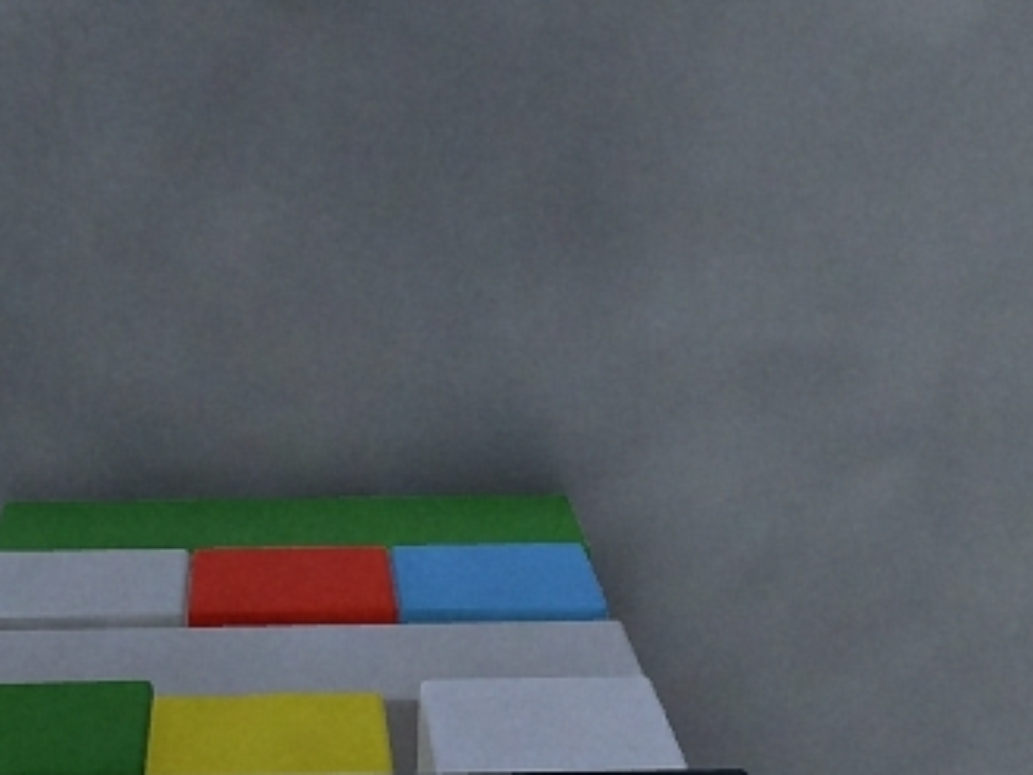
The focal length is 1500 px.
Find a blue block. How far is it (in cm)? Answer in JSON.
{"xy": [431, 585], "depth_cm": 11.9}
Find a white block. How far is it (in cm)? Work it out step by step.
Position in the image: (573, 710)
Opposite edges: (418, 726), (668, 722)
Span in pixels = √((668 - 418)² + (726 - 722)²) = 250 px
Real span ≈ 1.7 cm
Distance = focal length × real span / span in pixels = 1500 × 1.7 / 250 = 10.2 cm
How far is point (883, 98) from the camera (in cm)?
12.7
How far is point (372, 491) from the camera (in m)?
0.14
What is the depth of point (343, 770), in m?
0.10
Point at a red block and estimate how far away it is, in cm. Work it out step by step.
Position in the image: (274, 597)
Opposite edges: (192, 586), (392, 586)
Span in pixels = 392 - 192 = 200 px
Real span ≈ 1.6 cm
Distance = focal length × real span / span in pixels = 1500 × 1.6 / 200 = 12.0 cm
